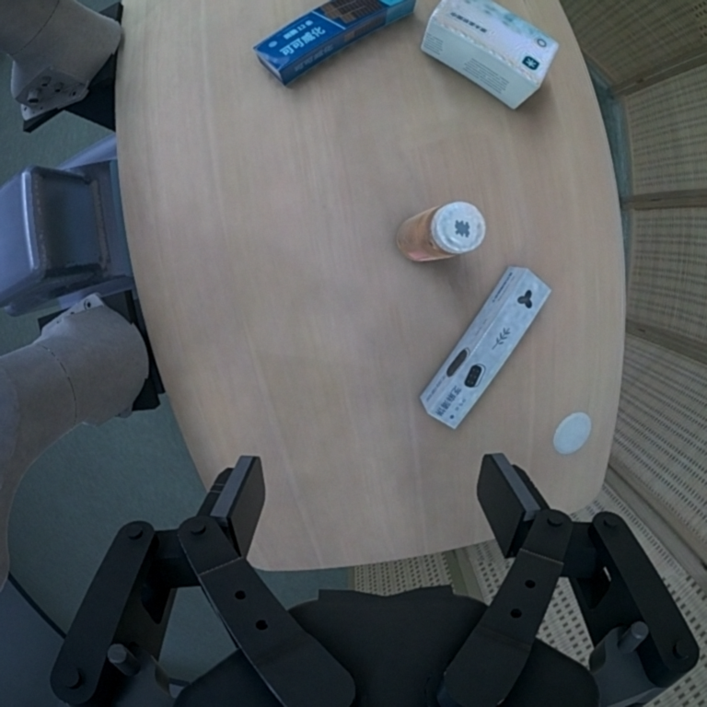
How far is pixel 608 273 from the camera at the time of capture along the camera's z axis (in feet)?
1.33

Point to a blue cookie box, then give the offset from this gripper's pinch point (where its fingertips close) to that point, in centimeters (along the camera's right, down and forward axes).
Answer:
(337, 31), offset (-2.6, -41.9, 15.0)

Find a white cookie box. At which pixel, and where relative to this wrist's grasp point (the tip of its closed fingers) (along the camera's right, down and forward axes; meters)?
[465,363], offset (0.121, -0.035, 0.255)

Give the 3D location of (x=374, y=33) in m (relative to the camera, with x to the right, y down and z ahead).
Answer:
(0.027, -0.413, 0.315)

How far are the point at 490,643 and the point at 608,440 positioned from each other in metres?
0.62

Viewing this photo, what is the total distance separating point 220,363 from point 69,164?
0.82 meters

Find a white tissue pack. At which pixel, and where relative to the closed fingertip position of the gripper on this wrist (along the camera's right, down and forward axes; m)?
(521, 68), offset (0.180, -0.363, 0.132)

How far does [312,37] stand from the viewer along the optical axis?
0.932 ft

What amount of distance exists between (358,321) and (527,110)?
371mm

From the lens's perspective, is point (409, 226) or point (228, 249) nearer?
point (409, 226)

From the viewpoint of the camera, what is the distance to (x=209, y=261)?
1.306ft

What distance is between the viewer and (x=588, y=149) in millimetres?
355

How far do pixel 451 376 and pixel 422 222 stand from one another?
191 millimetres

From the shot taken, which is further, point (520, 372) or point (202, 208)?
point (520, 372)

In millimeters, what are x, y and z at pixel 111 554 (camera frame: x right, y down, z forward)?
(-64, 53, 65)

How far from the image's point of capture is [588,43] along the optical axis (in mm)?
730

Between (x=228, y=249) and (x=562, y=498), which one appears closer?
(x=228, y=249)

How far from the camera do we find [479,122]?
0.35 metres

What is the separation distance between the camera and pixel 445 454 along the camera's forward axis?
1.563 feet

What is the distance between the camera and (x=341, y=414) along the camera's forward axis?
1.496ft
